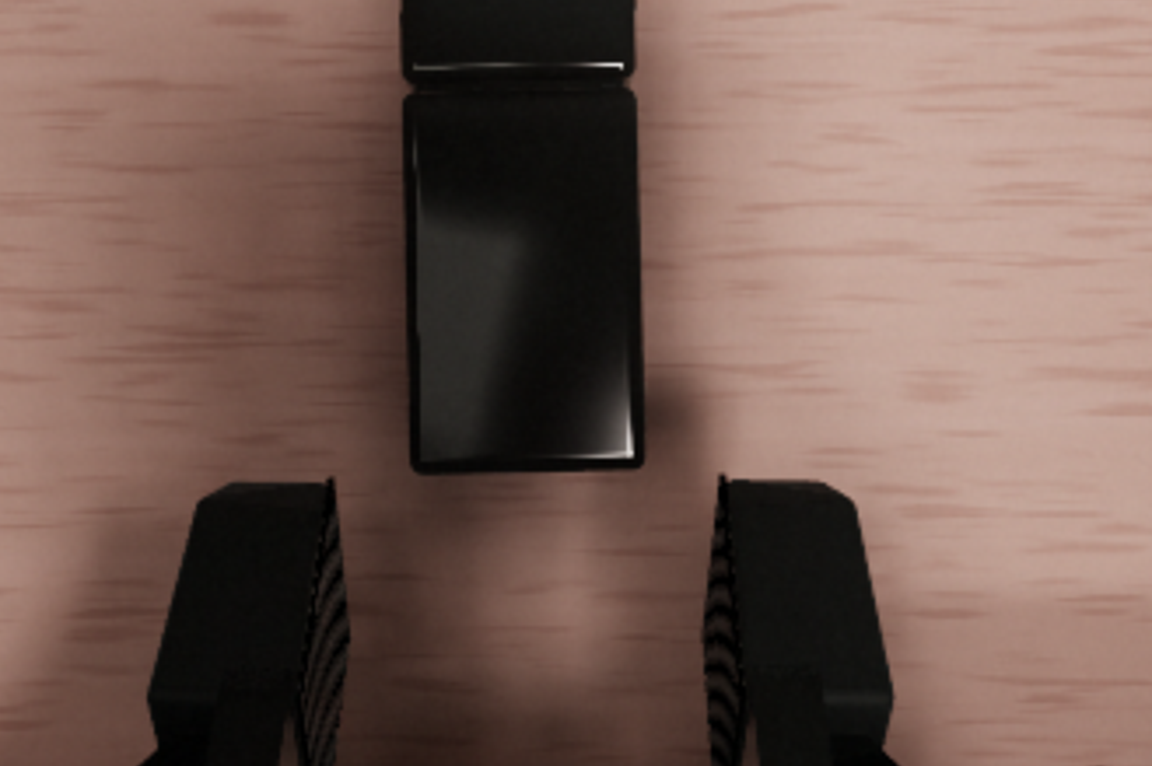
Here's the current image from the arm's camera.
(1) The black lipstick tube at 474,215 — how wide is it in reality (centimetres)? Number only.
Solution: 1.9
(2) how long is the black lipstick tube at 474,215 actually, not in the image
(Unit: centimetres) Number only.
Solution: 3.8
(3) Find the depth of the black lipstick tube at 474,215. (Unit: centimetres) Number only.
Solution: 13.9
